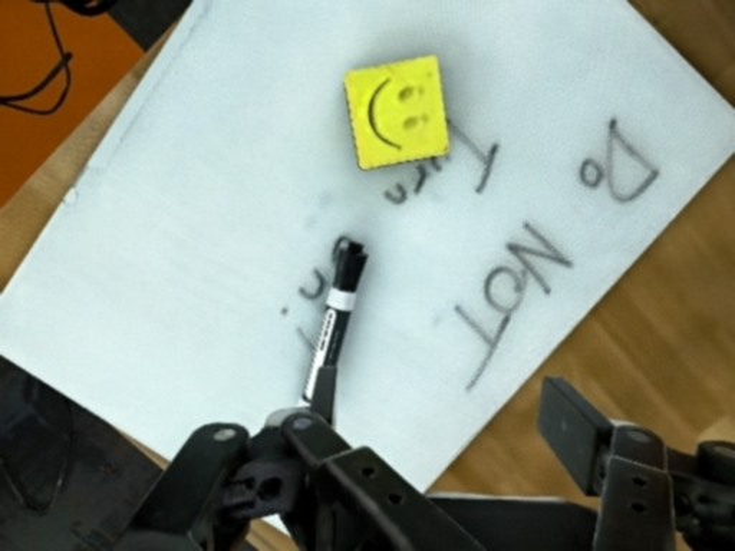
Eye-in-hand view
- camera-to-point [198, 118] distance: 25.4 centimetres
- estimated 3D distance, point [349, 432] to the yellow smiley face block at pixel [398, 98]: 21.3 centimetres
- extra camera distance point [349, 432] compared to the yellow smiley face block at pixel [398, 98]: 6.3 centimetres
